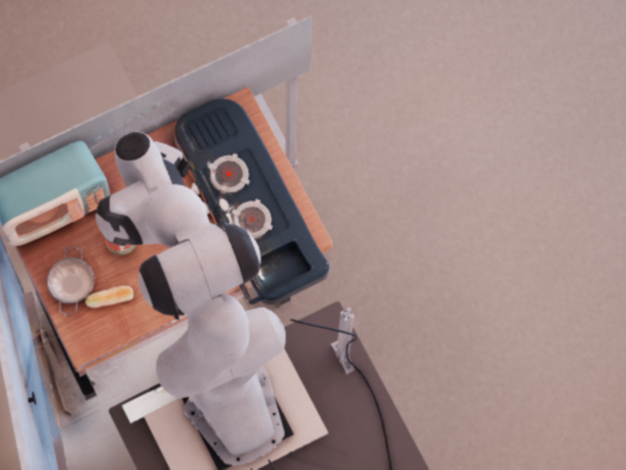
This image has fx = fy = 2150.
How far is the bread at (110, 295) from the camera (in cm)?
443.2
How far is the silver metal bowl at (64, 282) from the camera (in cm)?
448.7
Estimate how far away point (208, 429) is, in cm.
436.8
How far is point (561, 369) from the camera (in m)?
5.18
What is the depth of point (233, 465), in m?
4.36
